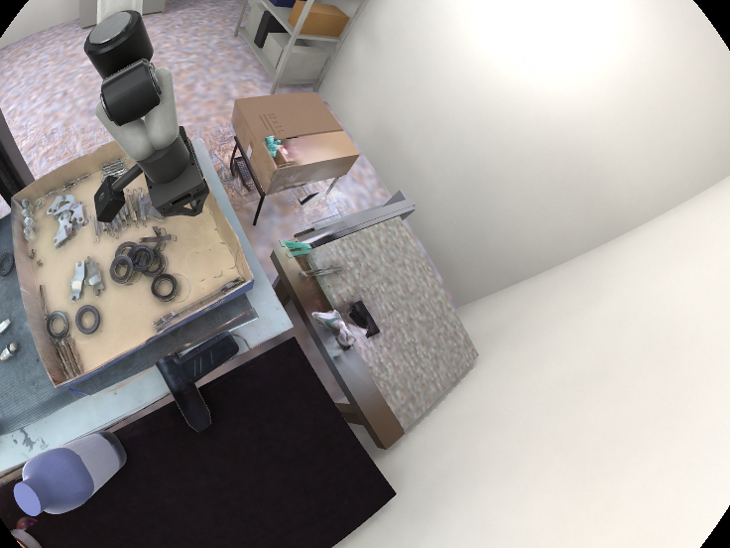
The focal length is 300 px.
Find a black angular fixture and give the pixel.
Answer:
(224, 343)

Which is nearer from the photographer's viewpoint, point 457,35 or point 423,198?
point 457,35

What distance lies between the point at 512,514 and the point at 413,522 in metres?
0.169

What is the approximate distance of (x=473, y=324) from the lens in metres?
1.366

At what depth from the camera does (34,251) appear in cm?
26.7

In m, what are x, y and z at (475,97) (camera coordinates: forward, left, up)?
(1.320, -0.588, 0.934)

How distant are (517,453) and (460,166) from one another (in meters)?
1.519

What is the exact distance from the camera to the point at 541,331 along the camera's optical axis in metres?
0.805

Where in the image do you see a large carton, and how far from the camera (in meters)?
(255, 119), 1.154 meters

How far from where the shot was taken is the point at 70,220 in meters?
0.323

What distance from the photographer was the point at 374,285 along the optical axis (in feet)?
2.628

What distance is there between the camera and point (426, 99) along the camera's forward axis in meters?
1.535

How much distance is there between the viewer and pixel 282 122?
1218 mm

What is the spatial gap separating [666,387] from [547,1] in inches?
61.96

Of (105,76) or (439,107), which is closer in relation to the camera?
(105,76)

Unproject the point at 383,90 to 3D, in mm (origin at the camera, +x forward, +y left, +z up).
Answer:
(1724, -125, 1213)

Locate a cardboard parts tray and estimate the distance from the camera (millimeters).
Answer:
(209, 238), 446 millimeters

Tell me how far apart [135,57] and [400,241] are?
0.810 metres

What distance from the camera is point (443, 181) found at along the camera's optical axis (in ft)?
5.576

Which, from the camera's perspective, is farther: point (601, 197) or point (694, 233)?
point (601, 197)
